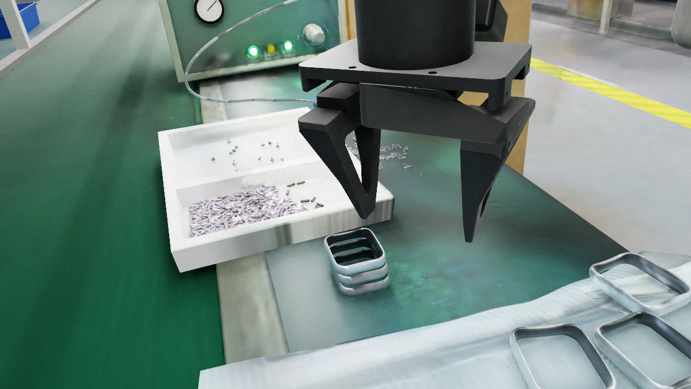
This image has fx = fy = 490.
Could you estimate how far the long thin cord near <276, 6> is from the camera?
roughly 68.2 centimetres
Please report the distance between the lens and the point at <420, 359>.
roughly 25.9 centimetres
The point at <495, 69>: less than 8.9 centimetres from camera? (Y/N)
N
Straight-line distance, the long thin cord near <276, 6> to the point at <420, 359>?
roughly 56.6 centimetres
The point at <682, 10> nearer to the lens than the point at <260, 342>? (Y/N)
N
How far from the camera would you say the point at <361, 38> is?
roughly 22.9 centimetres
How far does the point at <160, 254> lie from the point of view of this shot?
roughly 43.6 centimetres
